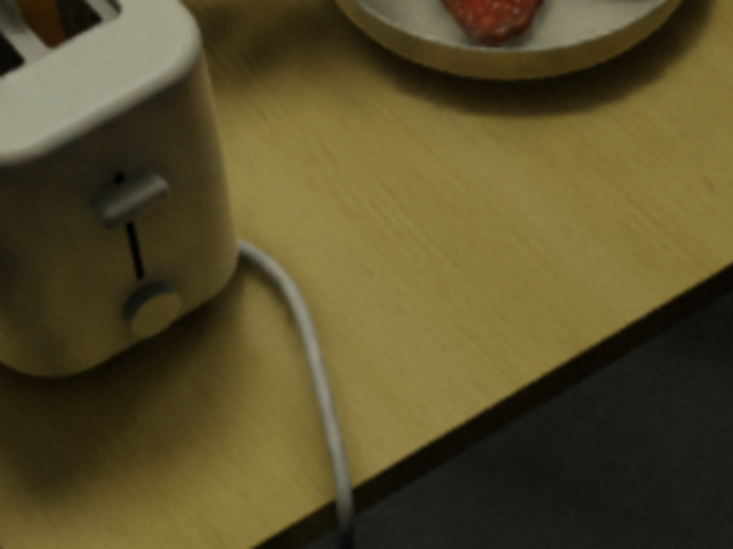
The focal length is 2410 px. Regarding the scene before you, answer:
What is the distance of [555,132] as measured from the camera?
1.23 metres

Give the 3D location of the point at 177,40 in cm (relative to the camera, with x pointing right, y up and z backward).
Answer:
(-8.2, 10.2, -104.5)

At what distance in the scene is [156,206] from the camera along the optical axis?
41.45 inches

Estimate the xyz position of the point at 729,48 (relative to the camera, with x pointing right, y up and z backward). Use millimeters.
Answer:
(188, 117, -1266)

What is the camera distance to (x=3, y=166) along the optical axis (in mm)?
1011

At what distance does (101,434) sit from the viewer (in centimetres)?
111.9

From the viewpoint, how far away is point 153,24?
1051 millimetres

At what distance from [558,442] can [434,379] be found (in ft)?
2.90

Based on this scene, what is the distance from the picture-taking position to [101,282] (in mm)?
1088

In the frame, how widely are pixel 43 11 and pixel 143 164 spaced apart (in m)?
0.09

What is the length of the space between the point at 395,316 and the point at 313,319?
1.53 inches

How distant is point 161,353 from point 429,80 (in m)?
0.22

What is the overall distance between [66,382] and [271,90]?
20.9 cm

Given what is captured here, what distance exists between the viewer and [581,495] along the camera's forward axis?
6.474 feet

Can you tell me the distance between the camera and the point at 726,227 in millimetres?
1190

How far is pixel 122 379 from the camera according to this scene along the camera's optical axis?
1139mm

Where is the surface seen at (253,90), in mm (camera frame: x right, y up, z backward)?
(-59, 96, -1255)
